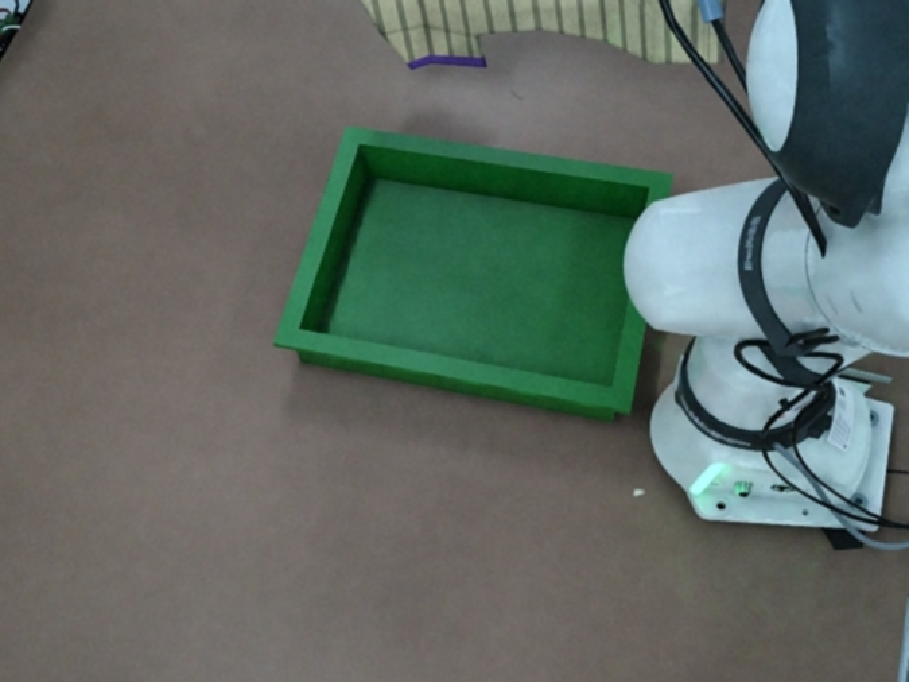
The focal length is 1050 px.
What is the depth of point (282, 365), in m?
1.164
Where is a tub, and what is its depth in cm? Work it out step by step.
Location: (547, 285)
Edge pixels: (449, 390), (493, 147)
Size in the image = √((493 - 449)² + (390 - 147)²) = 247 px
True size ≈ 28.4 cm
Depth = focal length · true size / size in the image = 1050 · 28.4 / 247 = 120.7 cm
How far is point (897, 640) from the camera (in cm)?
97.8
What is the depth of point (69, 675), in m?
1.042
